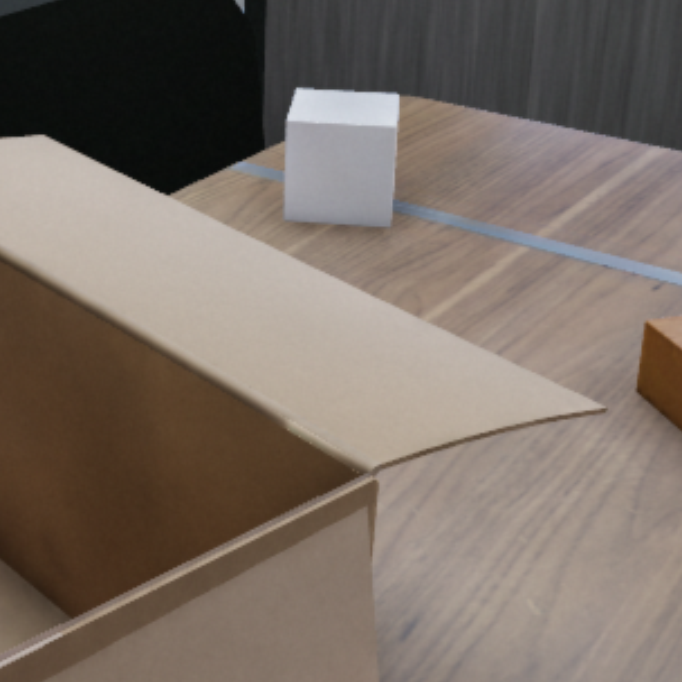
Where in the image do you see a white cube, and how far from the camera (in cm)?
(321, 135), 84.8 cm

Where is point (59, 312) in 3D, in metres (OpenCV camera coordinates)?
(-0.090, -0.009, 0.459)

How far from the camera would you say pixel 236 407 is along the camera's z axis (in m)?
0.41

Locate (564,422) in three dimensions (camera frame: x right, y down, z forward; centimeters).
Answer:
(10.1, 3.7, 67.2)

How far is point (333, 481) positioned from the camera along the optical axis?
0.38 m

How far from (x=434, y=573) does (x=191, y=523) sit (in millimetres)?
152

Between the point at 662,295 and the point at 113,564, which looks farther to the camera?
the point at 662,295

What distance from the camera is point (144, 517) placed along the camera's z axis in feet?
1.50

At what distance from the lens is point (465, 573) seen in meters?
0.56

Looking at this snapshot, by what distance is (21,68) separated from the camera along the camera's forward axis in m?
1.84

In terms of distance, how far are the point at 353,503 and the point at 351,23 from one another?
2.06 meters

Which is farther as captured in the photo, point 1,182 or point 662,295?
point 662,295

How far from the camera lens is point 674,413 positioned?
0.67m

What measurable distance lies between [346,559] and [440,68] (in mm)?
1998

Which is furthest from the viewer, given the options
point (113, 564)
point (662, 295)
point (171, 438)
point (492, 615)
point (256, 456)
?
point (662, 295)

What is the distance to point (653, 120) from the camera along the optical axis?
2160 millimetres

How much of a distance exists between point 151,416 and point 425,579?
6.48 inches

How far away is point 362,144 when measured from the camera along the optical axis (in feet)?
2.79
